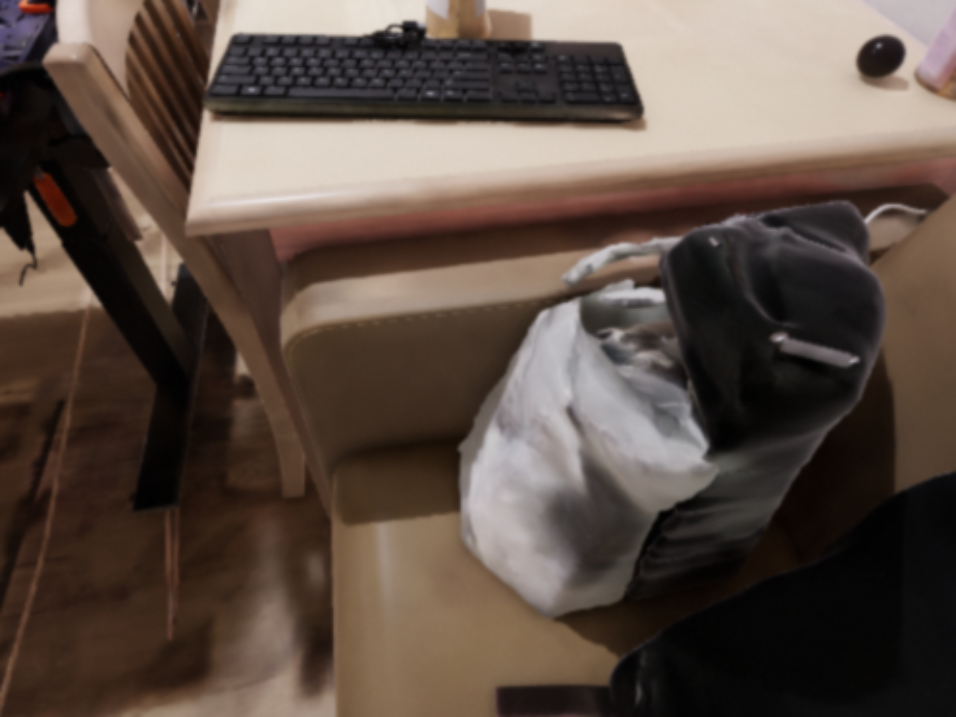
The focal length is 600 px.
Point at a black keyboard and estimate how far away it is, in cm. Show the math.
Pixel: (450, 68)
Endpoints: (217, 67), (631, 74)
Size in pixels = √((631 - 217)² + (74 - 67)²) = 414 px
True size ≈ 44.4 cm
Depth = focal length · true size / size in pixels = 600 · 44.4 / 414 = 64.3 cm
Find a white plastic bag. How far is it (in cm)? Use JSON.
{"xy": [596, 450], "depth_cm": 45.4}
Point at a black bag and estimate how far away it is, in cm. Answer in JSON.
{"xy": [771, 369], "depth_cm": 31.2}
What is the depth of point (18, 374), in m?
1.30
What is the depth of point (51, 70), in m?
0.49
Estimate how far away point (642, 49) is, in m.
0.74
